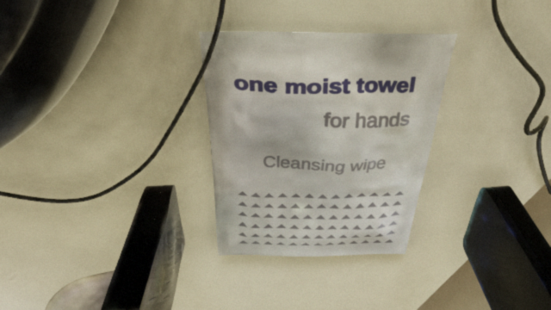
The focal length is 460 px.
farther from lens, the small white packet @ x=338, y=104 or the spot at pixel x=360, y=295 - The spot at pixel x=360, y=295
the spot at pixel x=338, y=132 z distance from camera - 13.0 cm
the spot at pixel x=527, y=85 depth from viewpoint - 12.6 cm
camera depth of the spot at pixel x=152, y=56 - 12.1 cm
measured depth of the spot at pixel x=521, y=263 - 9.6 cm
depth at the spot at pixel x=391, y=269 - 17.0 cm
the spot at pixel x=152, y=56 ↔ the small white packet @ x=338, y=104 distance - 5.1 cm
